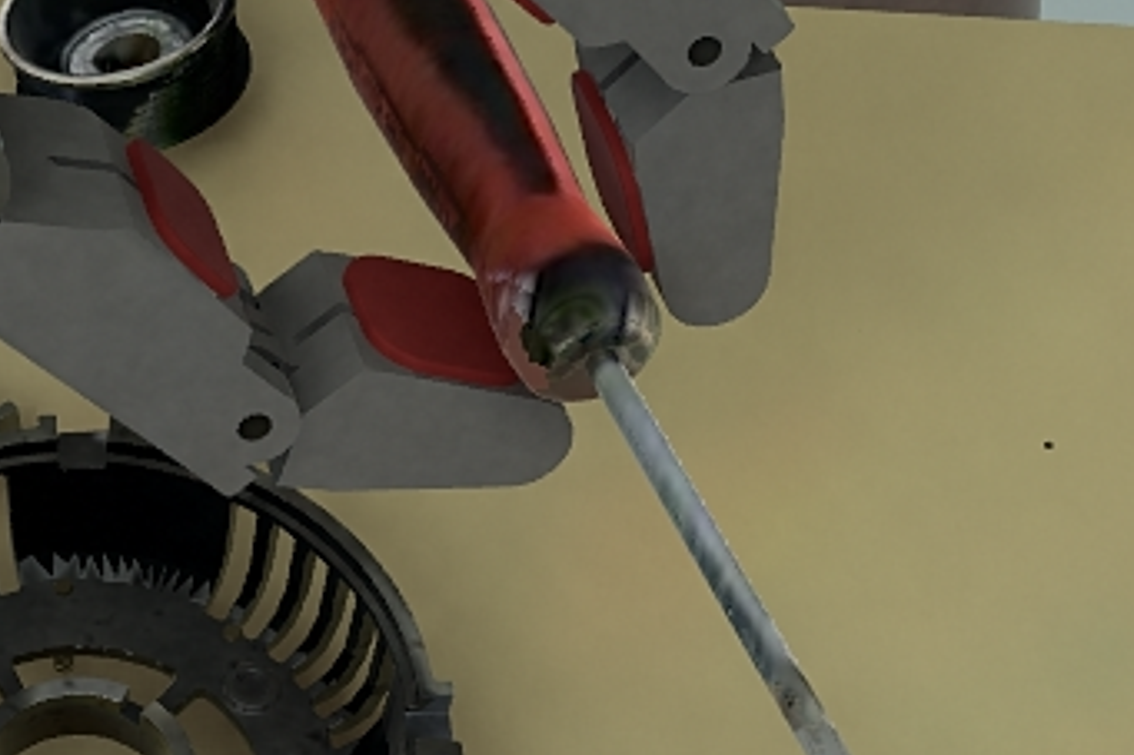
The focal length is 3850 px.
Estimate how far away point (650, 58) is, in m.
0.615
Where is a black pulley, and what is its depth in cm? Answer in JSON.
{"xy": [78, 58], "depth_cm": 98.0}
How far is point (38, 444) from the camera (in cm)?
82.4
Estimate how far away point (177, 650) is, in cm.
83.6
